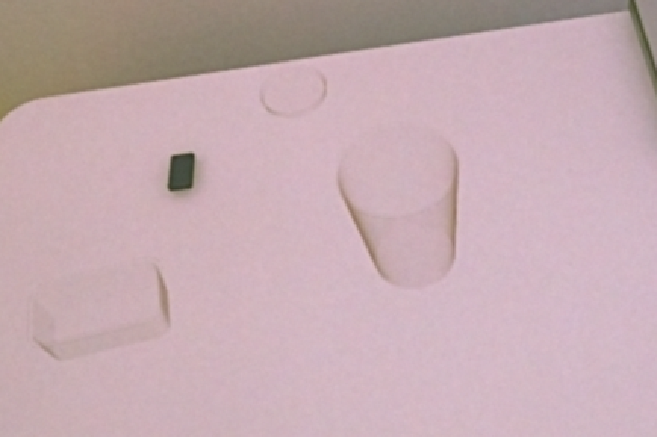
- distance camera to the container seen at (x=55, y=315) (cm): 65.5
- distance camera to the lid seen at (x=294, y=99) (cm): 75.2
- distance camera to the cup seen at (x=382, y=194) (cm): 63.1
- the cup seen at (x=382, y=194) overall length (cm): 11.0
- the cup seen at (x=382, y=194) width, estimated (cm): 7.0
- true width of the container seen at (x=55, y=315) (cm): 5.7
- physical length of the container seen at (x=55, y=315) (cm): 9.6
